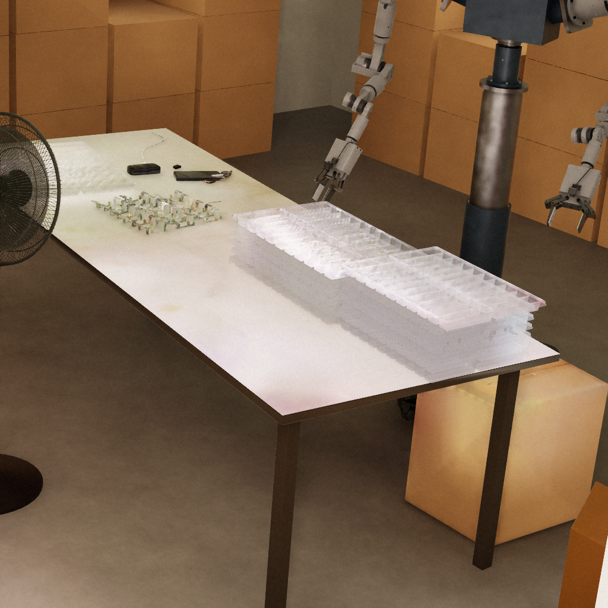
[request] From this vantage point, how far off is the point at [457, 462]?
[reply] approx. 4.42 m
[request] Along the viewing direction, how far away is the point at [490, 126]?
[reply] approx. 4.76 m
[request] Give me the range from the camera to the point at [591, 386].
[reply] approx. 4.43 m
